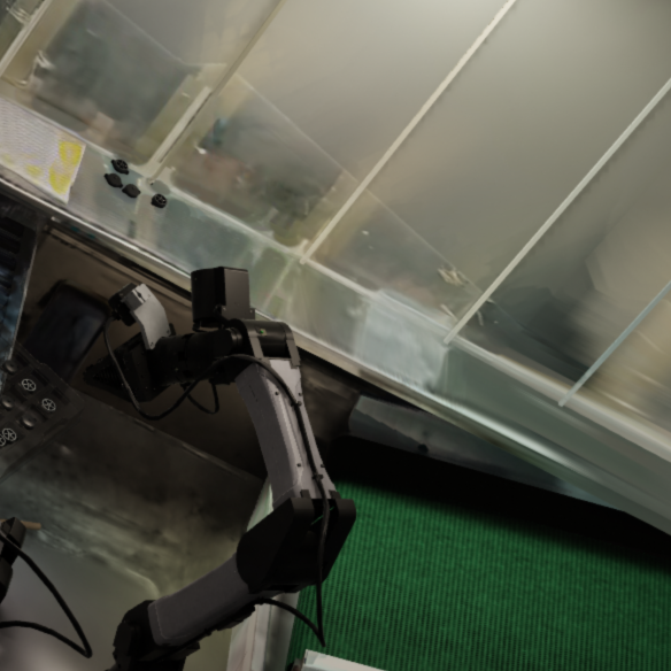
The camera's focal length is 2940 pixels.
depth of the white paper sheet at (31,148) 3.58m
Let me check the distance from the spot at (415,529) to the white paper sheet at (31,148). 0.70m
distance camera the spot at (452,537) 3.79m
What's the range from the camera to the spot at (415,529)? 3.79m
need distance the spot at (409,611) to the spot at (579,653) 0.22m
